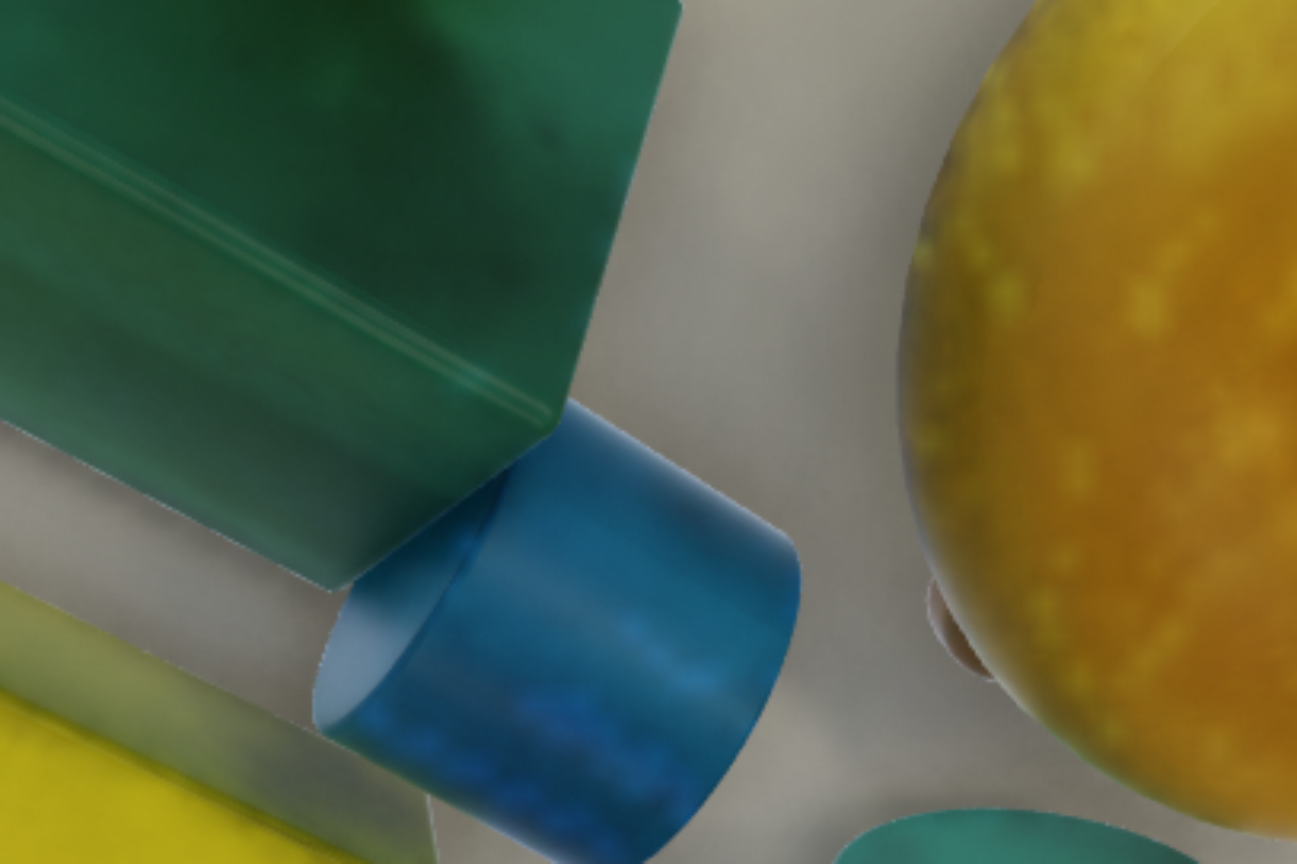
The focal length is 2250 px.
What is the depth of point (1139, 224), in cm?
13.2
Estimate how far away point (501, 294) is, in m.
0.131
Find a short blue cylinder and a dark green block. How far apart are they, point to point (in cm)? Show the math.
Short blue cylinder: pixel (527, 604), depth ≈ 14.0 cm
Dark green block: pixel (246, 103), depth ≈ 12.8 cm
Difference across the image ≈ 3.2 cm
Depth difference = 14.0 − 12.8 = 1.2 cm
Total distance = √(difference across the image² + depth difference²) = √(3.2² + 1.2²) = 3.4 cm
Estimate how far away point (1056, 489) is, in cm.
13.9
